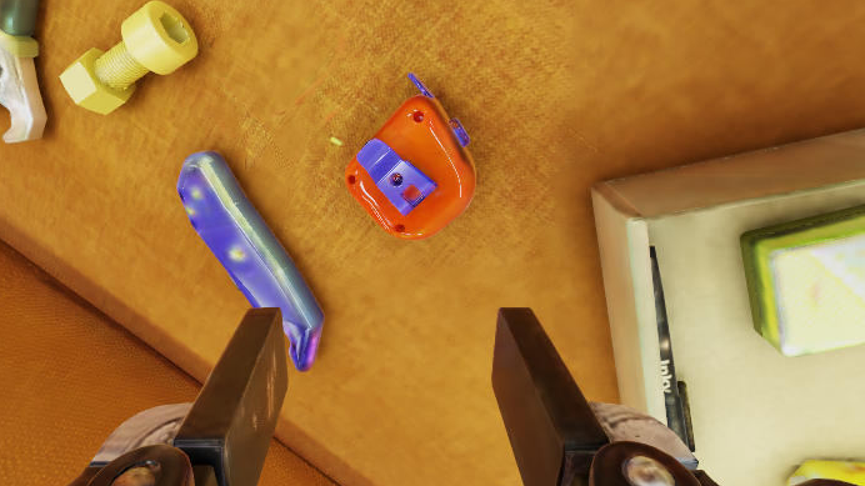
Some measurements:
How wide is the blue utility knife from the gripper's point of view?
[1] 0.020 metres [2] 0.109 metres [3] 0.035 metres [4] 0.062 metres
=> 3
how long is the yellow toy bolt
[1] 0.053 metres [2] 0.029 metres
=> 1
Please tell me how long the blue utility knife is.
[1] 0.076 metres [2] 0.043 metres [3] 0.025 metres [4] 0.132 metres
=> 4
